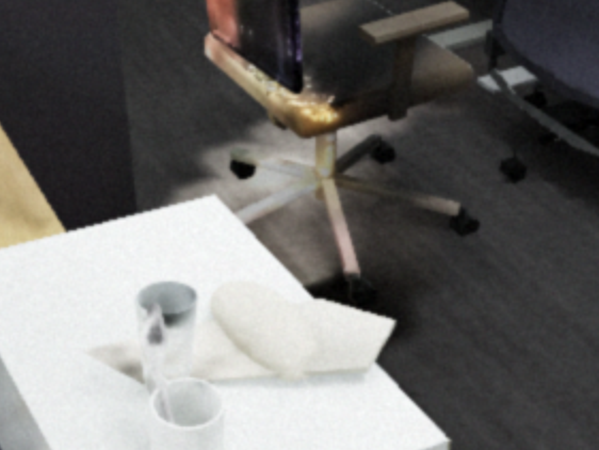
For this image, determine the depth of the napkins located at x=284, y=346. Give it in centimetres. 121.9
Pixel x=314, y=414 or pixel x=180, y=235: which one is farther away from the camera? pixel x=180, y=235
How far back from the lens is pixel x=101, y=442? Give it in centimetres. 113.4
Could you estimate how far pixel x=312, y=374 is from the camera? Give it in centimetres. 121.4
distance from camera to pixel x=109, y=434? Give it in centimetres. 114.4
Next, the distance between pixel x=312, y=374 and the napkins located at x=284, y=346. Give it in centimetres. 3.8
How far into the scene is pixel x=1, y=355, counting from the camera? Give it in centimetres. 124.0
What's the z-distance of pixel x=423, y=425 from the camera? Give it in centimetres. 117.0
